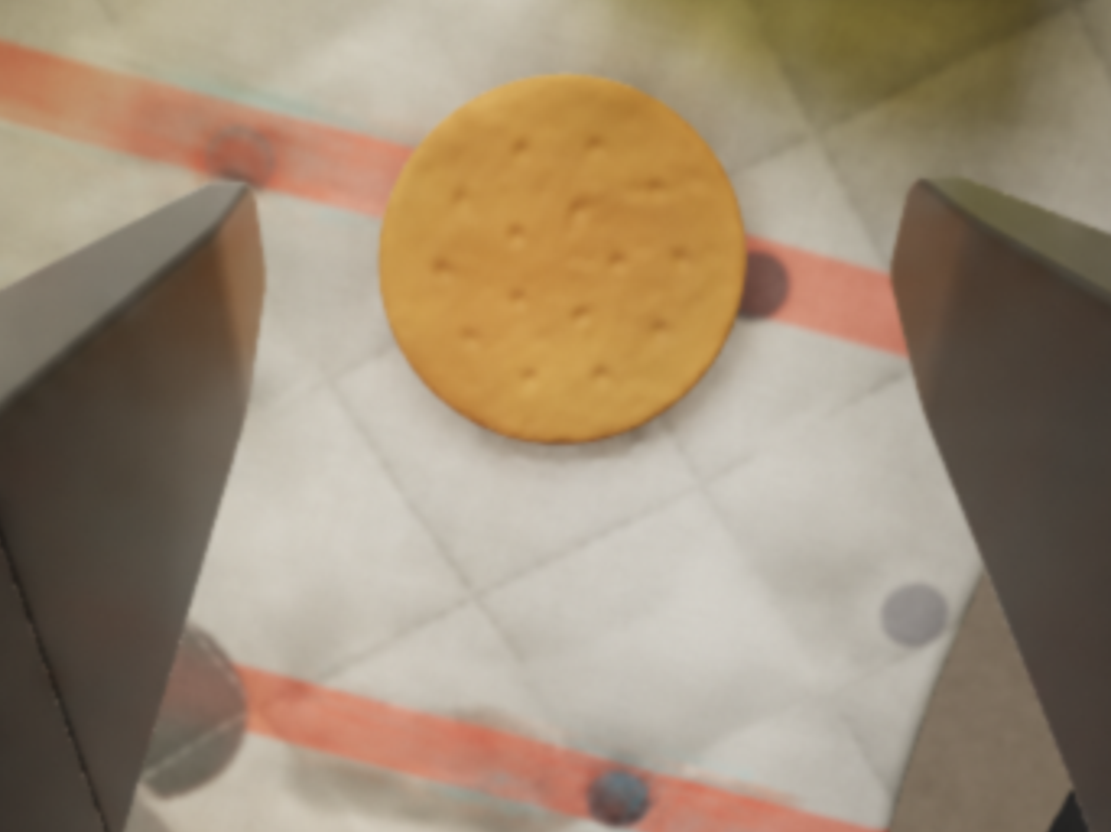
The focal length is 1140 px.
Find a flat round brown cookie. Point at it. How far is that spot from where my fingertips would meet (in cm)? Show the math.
Where the fingertips would meet: pixel (576, 236), depth: about 10.6 cm
Flat round brown cookie: pixel (550, 287), depth: about 13.5 cm
Ahead = object depth - fingertip depth = 13.5 - 10.6 = 2.9 cm
Right of the fingertips: about 0.0 cm
Down from the fingertips: about 0.1 cm
Straight-line distance = sqrt(ahead^2 + right^2 + down^2) = sqrt(2.9^2 + 0.0^2 + 0.1^2) = 2.9 cm
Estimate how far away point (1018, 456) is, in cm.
8.4
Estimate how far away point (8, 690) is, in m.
0.06
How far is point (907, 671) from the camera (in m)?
0.15
